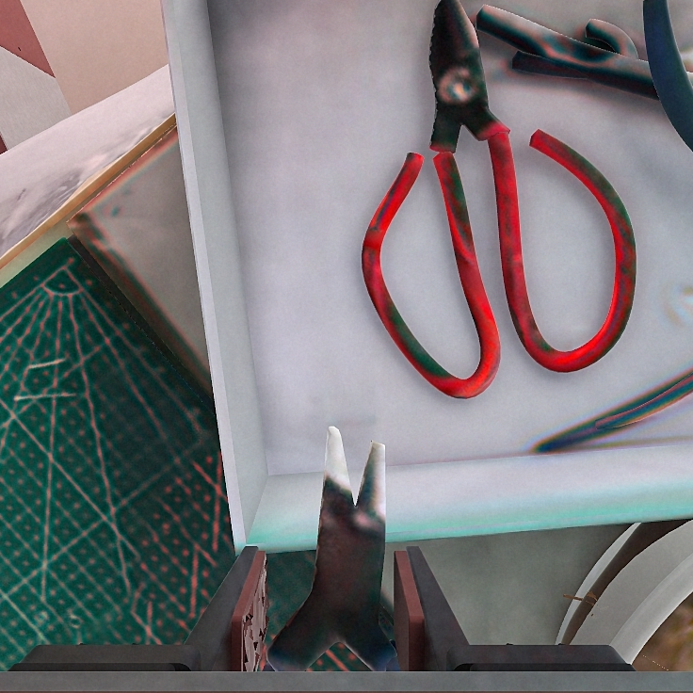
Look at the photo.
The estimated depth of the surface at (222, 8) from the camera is 0.244m.
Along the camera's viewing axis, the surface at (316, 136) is 0.250m out.
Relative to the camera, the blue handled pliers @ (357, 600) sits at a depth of 0.175m.
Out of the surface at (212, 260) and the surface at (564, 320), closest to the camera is the surface at (212, 260).
